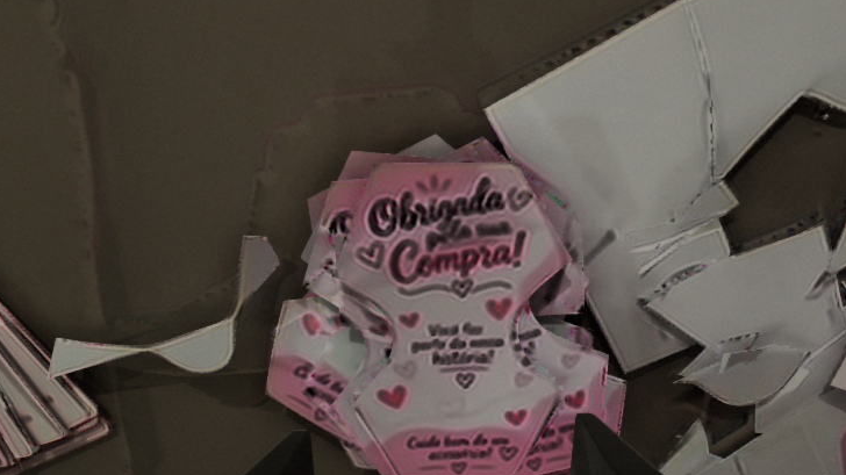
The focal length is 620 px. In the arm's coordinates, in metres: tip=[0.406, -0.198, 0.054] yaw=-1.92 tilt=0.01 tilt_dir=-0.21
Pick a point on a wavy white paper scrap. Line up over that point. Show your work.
Wavy white paper scrap: pixel (207, 347)
Spot straight below the gripper: (444, 338)
Offset right in the picture ≈ -0.055 m
Offset up in the picture ≈ -0.004 m
Picture right, in the arm's axes = (cos(yaw), sin(yaw)) = (cos(-1.92), sin(-1.92)) = (-0.342, -0.940)
Picture up, in the arm's axes = (-sin(yaw), cos(yaw)) = (0.940, -0.342)
Move = offset right × picture right + offset up × picture up = -0.055 × (-0.342, -0.940) + (-0.004) × (0.940, -0.342) = (0.015, 0.053) m
Goal = tip + move = (0.406, -0.198) + (0.015, 0.053) = (0.421, -0.145) m
Length of the move = √(0.015² + 0.053²) = 0.055 m
Lined up to begin with (within 0.02 m)? 0.055 ≥ 0.02, so no
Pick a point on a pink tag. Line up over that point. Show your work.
Pink tag: pixel (473, 261)
Spot straight below the gripper: (444, 338)
Offset right in the picture ≈ 0.006 m
Offset up in the picture ≈ 0.020 m
Picture right, in the arm's axes = (cos(yaw), sin(yaw)) = (cos(-1.92), sin(-1.92)) = (-0.342, -0.940)
Picture up, in the arm's axes = (-sin(yaw), cos(yaw)) = (0.940, -0.342)
Move = offset right × picture right + offset up × picture up = 0.006 × (-0.342, -0.940) + 0.020 × (0.940, -0.342) = (0.017, -0.012) m
Goal = tip + move = (0.406, -0.198) + (0.017, -0.012) = (0.423, -0.210) m
Length of the move = √(0.017² + (-0.012)²) = 0.021 m
Lined up to begin with (within 0.02 m)? 0.021 ≥ 0.02, so no
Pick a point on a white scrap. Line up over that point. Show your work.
White scrap: pixel (839, 38)
Spot straight below the gripper: (444, 338)
Offset right in the picture ≈ 0.083 m
Offset up in the picture ≈ 0.067 m
Picture right, in the arm's axes = (cos(yaw), sin(yaw)) = (cos(-1.92), sin(-1.92)) = (-0.342, -0.940)
Picture up, in the arm's axes = (-sin(yaw), cos(yaw)) = (0.940, -0.342)
Move = offset right × picture right + offset up × picture up = 0.083 × (-0.342, -0.940) + 0.067 × (0.940, -0.342) = (0.035, -0.101) m
Goal = tip + move = (0.406, -0.198) + (0.035, -0.101) = (0.441, -0.299) m
Length of the move = √(0.035² + (-0.101)²) = 0.107 m
Lined up to begin with (within 0.02 m)? 0.107 ≥ 0.02, so no
